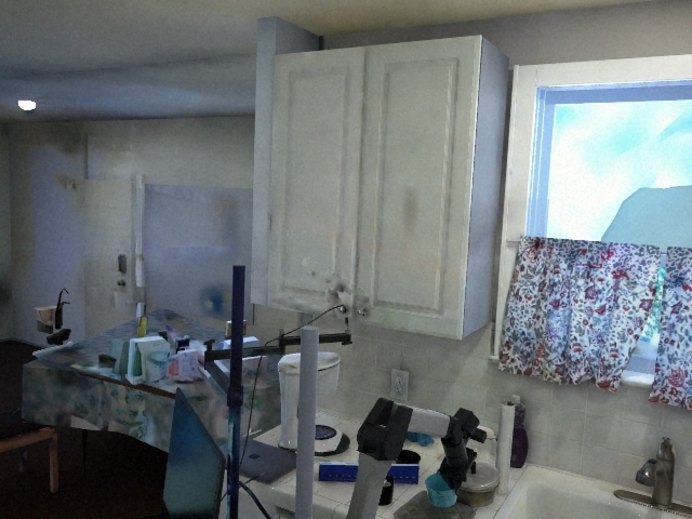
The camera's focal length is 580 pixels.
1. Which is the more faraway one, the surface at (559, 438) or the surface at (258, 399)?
surface at (258, 399)
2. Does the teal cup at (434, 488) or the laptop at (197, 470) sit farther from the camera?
teal cup
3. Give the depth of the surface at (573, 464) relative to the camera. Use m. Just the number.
1.94
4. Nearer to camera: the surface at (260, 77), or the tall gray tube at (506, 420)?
tall gray tube at (506, 420)
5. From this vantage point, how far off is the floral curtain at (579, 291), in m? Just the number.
1.85
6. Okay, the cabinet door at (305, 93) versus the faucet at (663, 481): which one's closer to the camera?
faucet
